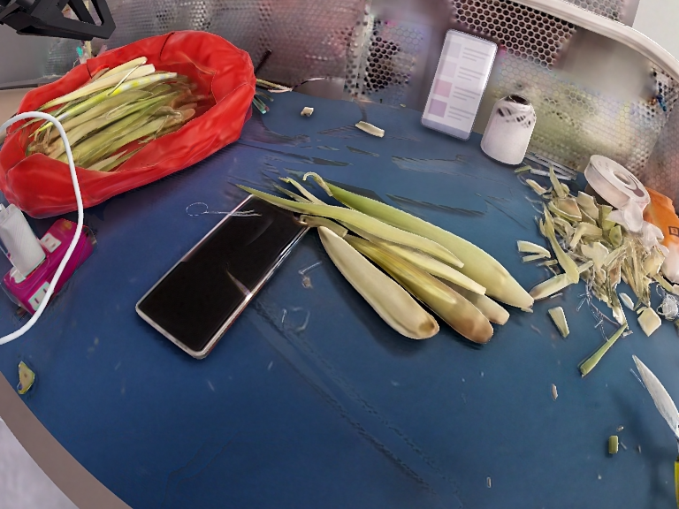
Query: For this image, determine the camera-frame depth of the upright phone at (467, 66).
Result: 41.7 cm
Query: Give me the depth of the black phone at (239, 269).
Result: 26.6 cm
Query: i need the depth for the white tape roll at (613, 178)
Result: 35.7 cm
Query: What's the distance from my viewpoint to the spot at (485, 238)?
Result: 33.0 cm
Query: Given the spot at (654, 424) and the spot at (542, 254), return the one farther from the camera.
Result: the spot at (542, 254)
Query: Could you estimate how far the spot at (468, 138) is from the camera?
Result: 46.1 cm
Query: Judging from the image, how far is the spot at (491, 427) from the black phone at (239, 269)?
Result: 22.9 cm
